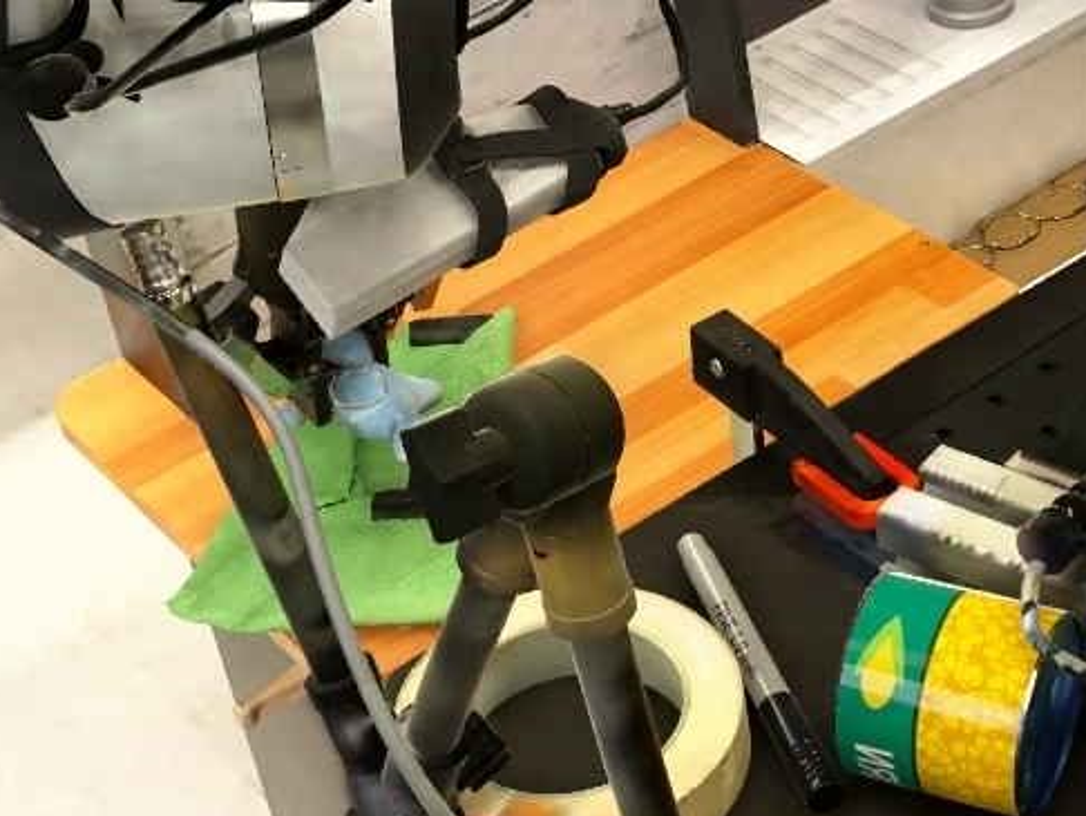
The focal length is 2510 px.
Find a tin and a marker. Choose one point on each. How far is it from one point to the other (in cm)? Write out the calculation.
Tin: at (935, 656), depth ≈ 74.1 cm
Marker: at (805, 745), depth ≈ 78.9 cm
Gap across the image ≈ 4.3 cm
Depth gap = 78.9 − 74.1 = 4.8 cm
Straight-line distance = √(gap across the image² + depth gap²) = √(4.3² + 4.8²) = 6.4 cm
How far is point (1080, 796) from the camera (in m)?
0.770
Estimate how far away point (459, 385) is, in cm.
123.1
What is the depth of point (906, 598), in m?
0.757
